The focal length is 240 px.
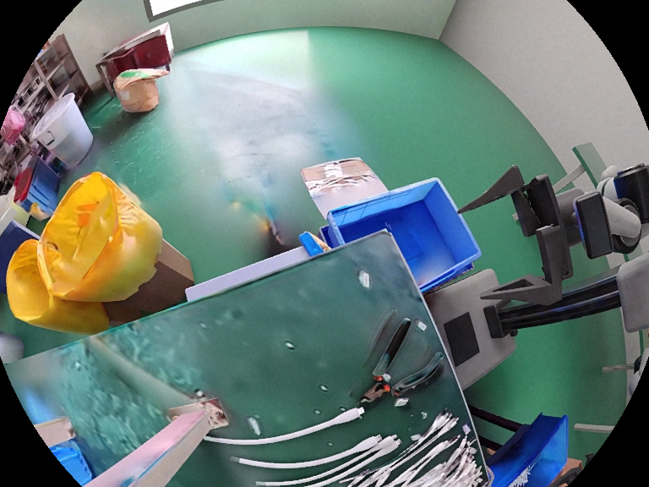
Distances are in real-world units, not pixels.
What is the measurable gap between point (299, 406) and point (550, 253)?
310 mm

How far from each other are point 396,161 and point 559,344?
188.7 centimetres

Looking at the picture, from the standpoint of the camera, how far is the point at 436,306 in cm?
86.7

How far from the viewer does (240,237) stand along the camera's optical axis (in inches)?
42.39

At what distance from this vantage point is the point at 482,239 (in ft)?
4.108

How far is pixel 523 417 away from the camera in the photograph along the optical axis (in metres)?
0.844

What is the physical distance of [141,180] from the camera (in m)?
1.122

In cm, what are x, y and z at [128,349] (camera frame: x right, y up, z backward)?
(-26.8, -14.5, -22.1)

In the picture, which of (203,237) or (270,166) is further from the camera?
(270,166)

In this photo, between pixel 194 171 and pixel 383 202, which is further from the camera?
pixel 194 171

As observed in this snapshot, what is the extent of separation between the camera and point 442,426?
23.3 centimetres

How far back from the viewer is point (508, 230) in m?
1.318

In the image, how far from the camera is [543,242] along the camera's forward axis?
0.149 meters

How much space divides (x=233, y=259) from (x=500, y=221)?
1695 millimetres

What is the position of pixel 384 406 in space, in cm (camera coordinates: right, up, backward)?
(7.6, -20.4, -24.2)

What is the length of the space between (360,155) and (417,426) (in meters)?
1.364

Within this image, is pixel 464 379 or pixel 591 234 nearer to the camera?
pixel 591 234
